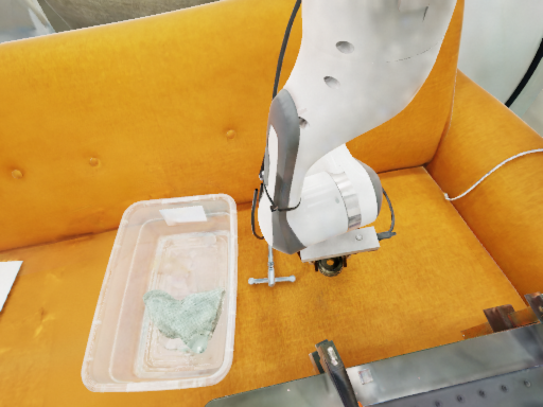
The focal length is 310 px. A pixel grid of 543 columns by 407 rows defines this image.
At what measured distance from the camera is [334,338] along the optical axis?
67.6cm

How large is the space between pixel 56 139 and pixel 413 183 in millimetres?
919

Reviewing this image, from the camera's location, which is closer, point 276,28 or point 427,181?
point 276,28

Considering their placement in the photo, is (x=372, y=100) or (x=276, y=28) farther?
(x=276, y=28)

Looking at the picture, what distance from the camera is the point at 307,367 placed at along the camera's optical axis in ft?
2.152

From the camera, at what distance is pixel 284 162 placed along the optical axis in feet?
1.013

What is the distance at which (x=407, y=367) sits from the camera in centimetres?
37.9

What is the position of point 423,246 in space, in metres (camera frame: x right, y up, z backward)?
(0.374, -0.105, -0.768)

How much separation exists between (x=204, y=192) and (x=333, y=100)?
25.67 inches

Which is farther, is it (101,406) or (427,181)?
(427,181)

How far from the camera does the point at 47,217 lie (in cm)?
83.2

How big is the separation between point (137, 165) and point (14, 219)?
37.0 centimetres

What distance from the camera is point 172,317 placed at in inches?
26.30

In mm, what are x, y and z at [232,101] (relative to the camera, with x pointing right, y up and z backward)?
(-91, 240, -732)

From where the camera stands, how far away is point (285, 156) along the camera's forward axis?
0.302 meters

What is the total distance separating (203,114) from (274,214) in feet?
1.466

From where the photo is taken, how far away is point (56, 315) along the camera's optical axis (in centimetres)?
76.8
